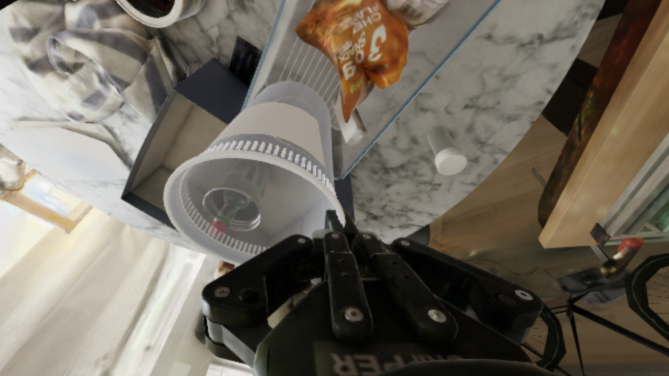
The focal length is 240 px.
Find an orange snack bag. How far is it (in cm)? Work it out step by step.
Pixel: (362, 59)
Opposite edges: (329, 59), (402, 19)
Span in the image = sqrt((402 - 329)^2 + (59 - 19)^2) = 83 px
True span: about 8.3 cm
Distance from the camera = focal length * true span / span in the image = 240 * 8.3 / 83 = 24.0 cm
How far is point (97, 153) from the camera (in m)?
0.50
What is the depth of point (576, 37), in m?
0.28
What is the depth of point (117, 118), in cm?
44.4
